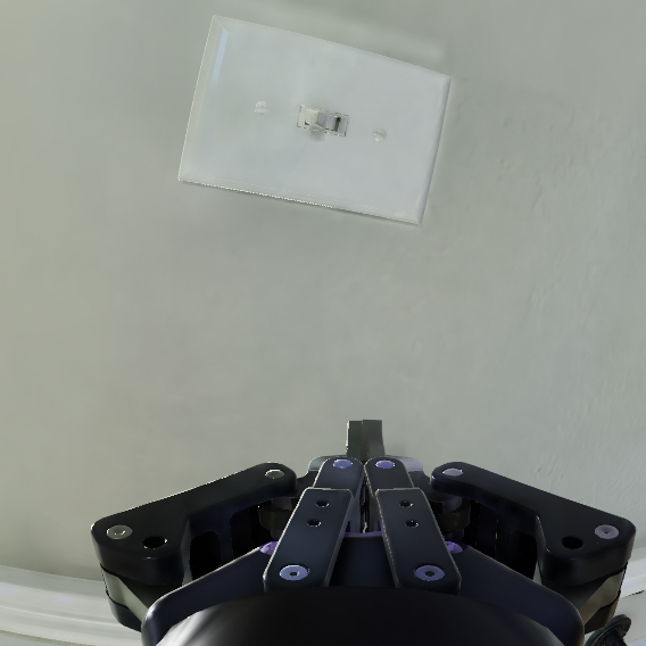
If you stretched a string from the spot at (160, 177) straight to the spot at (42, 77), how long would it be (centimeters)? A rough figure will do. 8cm.
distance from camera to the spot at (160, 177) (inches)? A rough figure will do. 10in.
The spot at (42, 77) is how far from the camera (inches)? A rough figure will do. 8in.
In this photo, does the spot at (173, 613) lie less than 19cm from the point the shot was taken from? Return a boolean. True
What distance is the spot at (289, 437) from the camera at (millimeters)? 301mm.
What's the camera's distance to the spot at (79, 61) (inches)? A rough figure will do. 8in.
